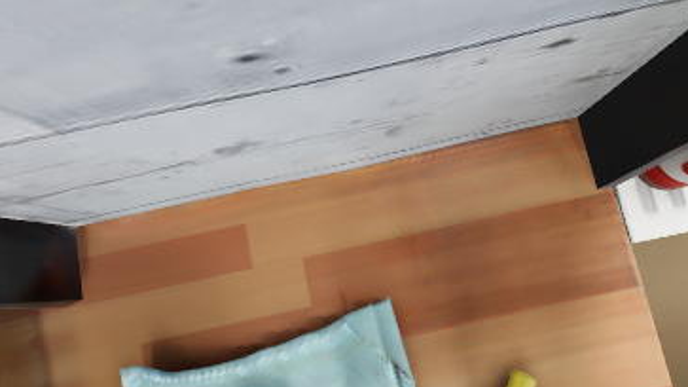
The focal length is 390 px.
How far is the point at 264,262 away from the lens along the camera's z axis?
24.6cm

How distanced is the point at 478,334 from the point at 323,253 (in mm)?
106

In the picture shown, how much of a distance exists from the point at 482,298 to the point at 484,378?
4.6 centimetres

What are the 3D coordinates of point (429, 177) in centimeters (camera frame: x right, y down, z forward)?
(5.6, -0.9, 24.2)

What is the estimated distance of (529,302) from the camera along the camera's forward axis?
0.721ft

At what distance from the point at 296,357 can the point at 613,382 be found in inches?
7.30

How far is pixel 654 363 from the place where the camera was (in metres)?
0.203

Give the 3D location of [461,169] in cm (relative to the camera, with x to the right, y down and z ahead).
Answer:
(7.6, -1.4, 24.0)

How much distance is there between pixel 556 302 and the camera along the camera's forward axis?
0.218 metres

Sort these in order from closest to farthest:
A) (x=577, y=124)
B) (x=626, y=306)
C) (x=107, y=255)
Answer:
1. (x=626, y=306)
2. (x=577, y=124)
3. (x=107, y=255)

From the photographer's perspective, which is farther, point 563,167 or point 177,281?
point 177,281

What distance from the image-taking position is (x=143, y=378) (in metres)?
0.223

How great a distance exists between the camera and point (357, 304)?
0.234m

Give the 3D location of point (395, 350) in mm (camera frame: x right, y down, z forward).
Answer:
(32, 92, 220)

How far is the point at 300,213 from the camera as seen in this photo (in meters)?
0.249

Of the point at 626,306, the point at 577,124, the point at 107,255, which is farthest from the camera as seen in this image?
the point at 107,255

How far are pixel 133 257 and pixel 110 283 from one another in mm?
21

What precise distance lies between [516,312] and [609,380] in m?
0.066

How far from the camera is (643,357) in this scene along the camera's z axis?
0.205 meters

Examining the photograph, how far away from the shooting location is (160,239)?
0.258 m

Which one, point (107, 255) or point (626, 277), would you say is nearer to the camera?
point (626, 277)

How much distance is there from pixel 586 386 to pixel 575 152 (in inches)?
5.55
